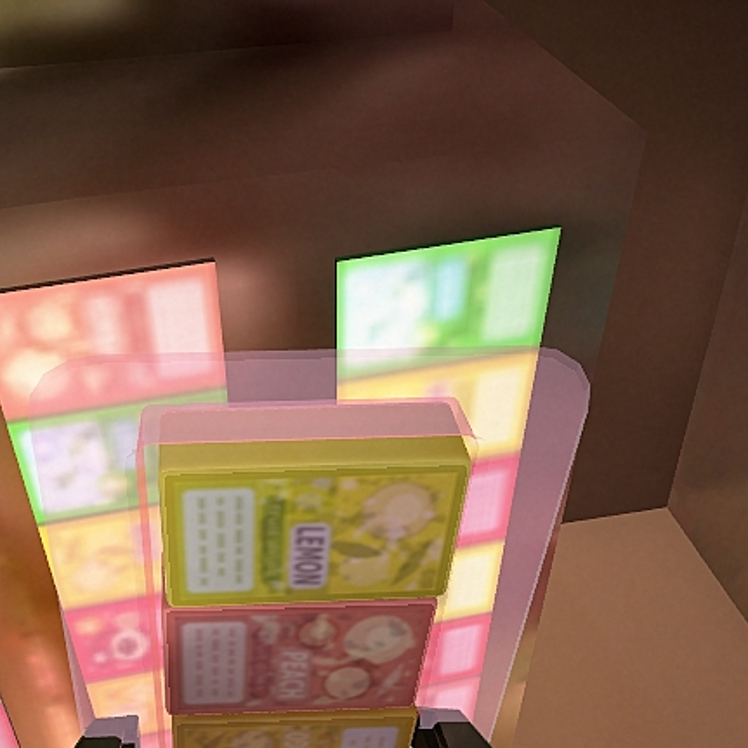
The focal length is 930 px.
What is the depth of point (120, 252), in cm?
9.4
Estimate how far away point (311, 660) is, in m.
0.088
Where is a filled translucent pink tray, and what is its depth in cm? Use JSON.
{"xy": [245, 493], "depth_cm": 7.4}
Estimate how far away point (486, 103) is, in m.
0.104
